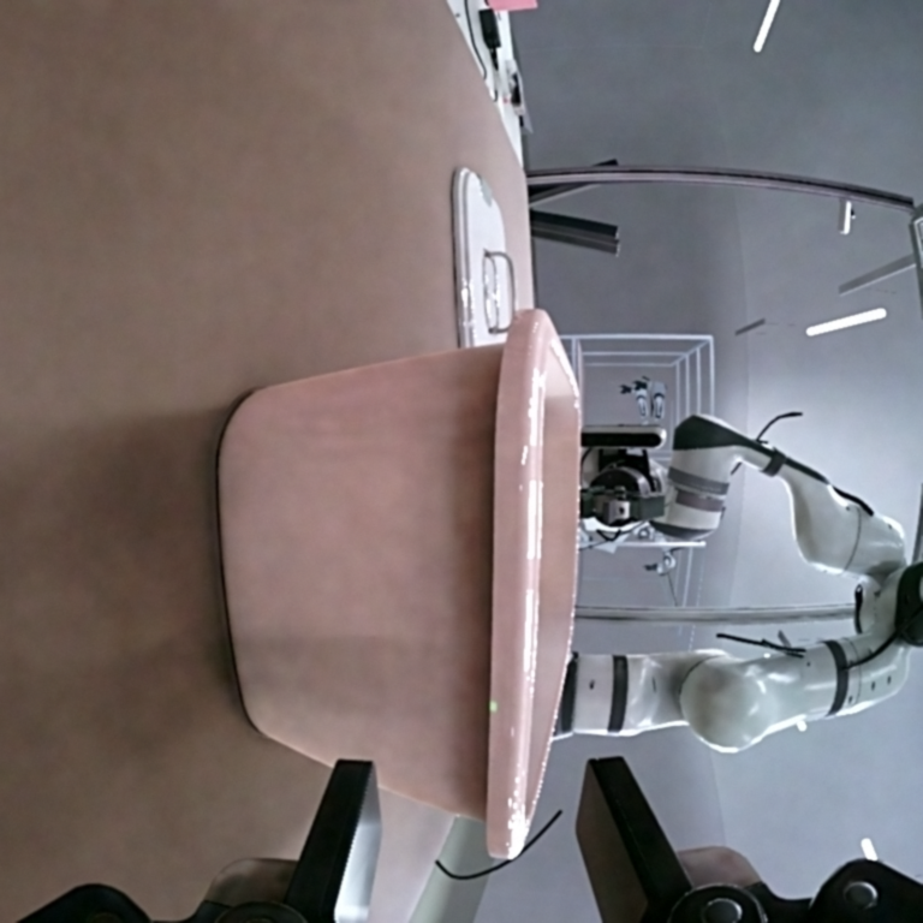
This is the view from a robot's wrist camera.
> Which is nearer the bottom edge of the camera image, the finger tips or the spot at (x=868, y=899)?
The spot at (x=868, y=899).
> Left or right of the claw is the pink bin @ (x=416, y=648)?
left
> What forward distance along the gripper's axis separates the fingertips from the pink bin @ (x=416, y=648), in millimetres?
77
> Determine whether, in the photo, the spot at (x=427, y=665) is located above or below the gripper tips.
Above.
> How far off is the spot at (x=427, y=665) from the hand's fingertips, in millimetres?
77
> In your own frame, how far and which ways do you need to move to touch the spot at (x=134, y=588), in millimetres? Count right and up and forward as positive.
(-128, +14, +70)
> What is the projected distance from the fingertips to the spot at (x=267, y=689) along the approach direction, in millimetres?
107
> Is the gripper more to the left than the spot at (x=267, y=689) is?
Nope.
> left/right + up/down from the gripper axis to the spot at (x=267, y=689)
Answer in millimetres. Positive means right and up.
(-91, -42)
